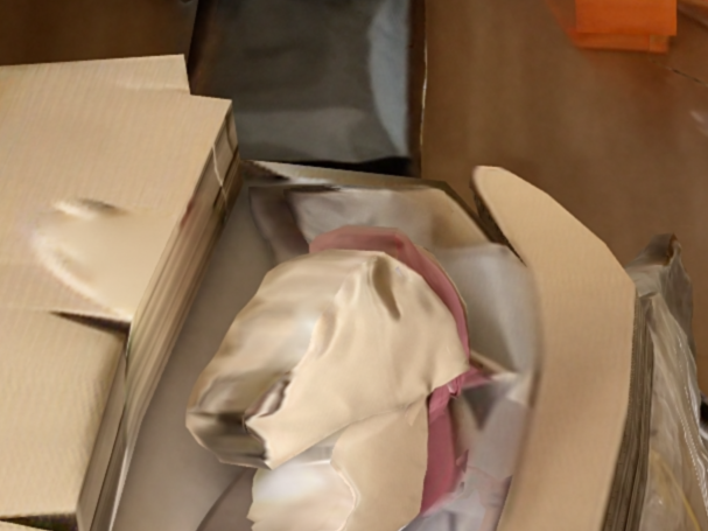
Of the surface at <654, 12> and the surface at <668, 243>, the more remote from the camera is the surface at <654, 12>.
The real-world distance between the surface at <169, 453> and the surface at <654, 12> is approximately 5 ft.
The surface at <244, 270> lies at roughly 7 ft from the camera.
